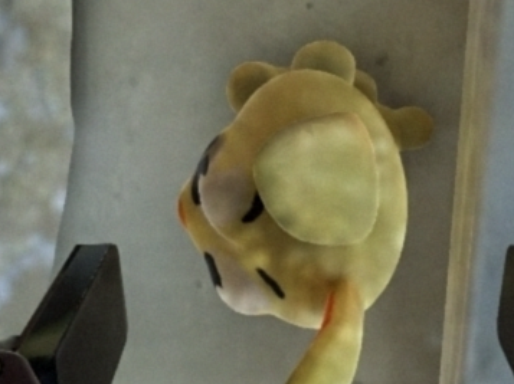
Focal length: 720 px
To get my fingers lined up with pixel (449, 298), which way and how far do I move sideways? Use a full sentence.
For the fingers to line up with pixel (449, 298), the hand should shift 0.037 meters right.
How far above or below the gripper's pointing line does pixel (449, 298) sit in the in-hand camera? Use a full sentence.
The TCP, moving up or down in the tool frame to center on pixel (449, 298), needs to go 0.028 meters down.
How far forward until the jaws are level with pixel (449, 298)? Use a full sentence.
Depth-wise, along the approach, pixel (449, 298) lies in front of the fingers by 0.034 meters.
